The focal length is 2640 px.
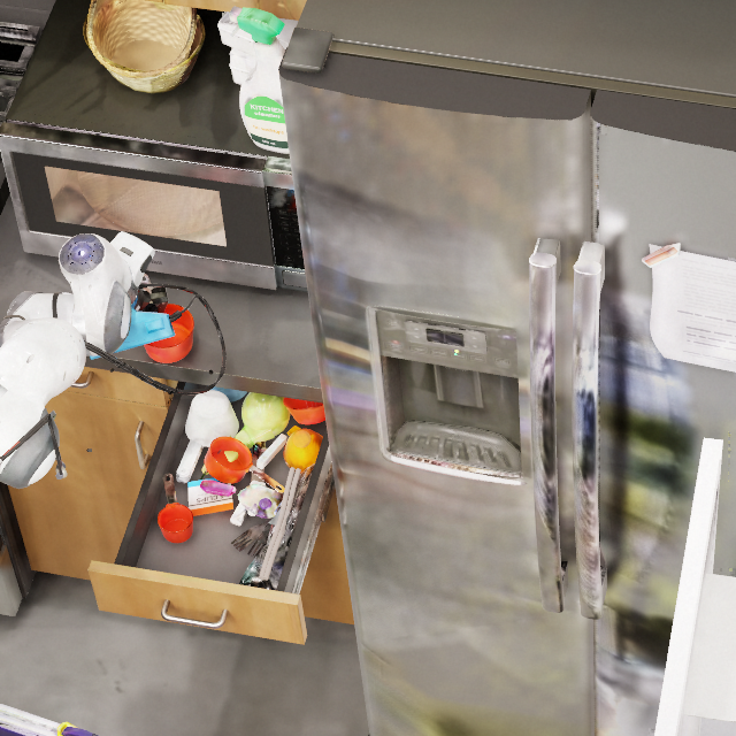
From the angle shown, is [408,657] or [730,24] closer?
[730,24]

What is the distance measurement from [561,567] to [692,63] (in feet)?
3.32

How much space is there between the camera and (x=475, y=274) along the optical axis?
3615 mm

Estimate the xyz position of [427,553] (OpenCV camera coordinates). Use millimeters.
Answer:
(94, 294, 4184)

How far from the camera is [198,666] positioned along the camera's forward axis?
194.78 inches

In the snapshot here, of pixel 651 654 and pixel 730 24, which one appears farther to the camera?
pixel 651 654

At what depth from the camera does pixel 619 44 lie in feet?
11.23

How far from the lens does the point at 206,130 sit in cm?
420.0

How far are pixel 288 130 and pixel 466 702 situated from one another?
4.460 feet

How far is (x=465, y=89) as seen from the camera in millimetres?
3396

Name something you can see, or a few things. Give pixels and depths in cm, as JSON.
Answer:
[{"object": "red cup", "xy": [214, 460], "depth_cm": 427.6}, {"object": "iridescent flat disc", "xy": [251, 495], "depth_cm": 427.0}, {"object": "white cup", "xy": [211, 422], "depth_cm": 432.4}]

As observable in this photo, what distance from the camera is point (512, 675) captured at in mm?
4406

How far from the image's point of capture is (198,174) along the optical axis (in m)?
4.18

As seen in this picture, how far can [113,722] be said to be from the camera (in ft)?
16.02

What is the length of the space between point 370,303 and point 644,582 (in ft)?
2.31

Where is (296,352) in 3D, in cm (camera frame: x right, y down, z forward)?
(-11.7, -2.5, 430.6)

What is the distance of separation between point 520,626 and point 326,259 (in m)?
0.88

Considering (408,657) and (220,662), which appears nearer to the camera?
(408,657)
